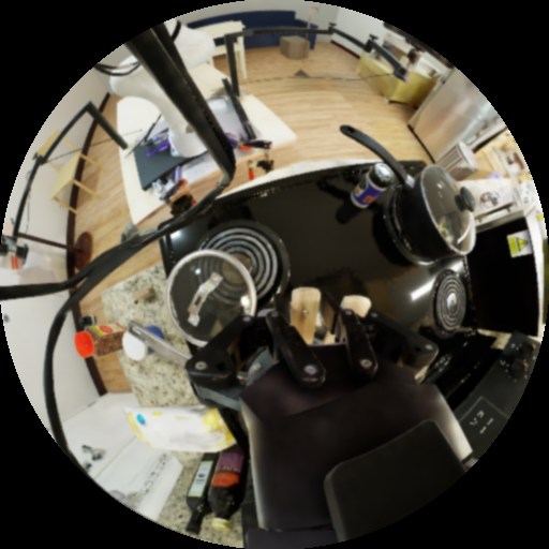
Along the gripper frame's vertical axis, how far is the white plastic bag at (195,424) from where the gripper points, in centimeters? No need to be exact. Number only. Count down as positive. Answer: 33
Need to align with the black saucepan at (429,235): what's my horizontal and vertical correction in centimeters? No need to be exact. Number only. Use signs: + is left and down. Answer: -28, -7
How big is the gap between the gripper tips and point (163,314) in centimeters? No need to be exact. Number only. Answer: 36
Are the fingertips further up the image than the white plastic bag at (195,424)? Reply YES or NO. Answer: YES
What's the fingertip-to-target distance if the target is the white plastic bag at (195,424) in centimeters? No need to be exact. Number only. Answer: 39
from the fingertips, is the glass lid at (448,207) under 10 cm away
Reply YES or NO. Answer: NO
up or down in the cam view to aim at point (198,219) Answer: up
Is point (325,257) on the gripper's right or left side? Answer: right
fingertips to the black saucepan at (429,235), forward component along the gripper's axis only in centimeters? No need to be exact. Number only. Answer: 12
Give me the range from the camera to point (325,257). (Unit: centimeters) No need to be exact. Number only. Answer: 35
